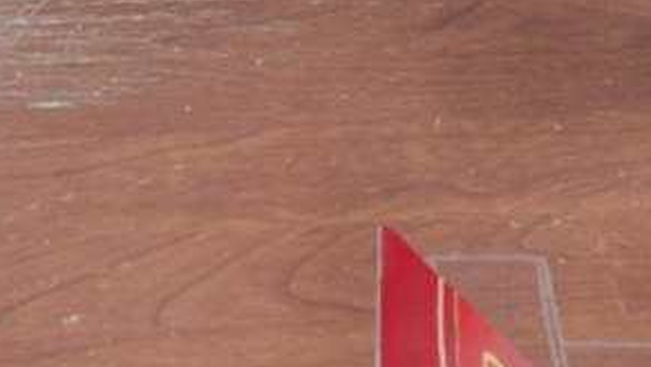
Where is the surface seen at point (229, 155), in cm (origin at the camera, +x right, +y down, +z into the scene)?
(-3.4, -1.0, 51.1)

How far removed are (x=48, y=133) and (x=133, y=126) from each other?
0.102ft

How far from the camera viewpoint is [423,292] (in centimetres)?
25.7

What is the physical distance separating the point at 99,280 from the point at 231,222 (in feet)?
0.160

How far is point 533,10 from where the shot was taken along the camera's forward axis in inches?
23.43

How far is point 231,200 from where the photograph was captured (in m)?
0.486

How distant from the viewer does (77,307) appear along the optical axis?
0.439m

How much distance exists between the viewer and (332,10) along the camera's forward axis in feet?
2.000

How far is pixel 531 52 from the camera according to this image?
56.2 centimetres

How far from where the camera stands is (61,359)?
16.46 inches

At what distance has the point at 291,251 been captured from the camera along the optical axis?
1.497 feet

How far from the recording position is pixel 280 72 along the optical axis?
22.18 inches

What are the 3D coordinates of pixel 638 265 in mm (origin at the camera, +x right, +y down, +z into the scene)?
(95, 25, 436)

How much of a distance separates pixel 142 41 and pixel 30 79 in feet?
0.163

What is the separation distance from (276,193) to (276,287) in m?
0.055

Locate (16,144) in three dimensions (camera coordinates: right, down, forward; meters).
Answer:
(-0.112, -0.014, 0.530)

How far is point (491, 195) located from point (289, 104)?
0.100 meters

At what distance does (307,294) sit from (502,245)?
0.210ft
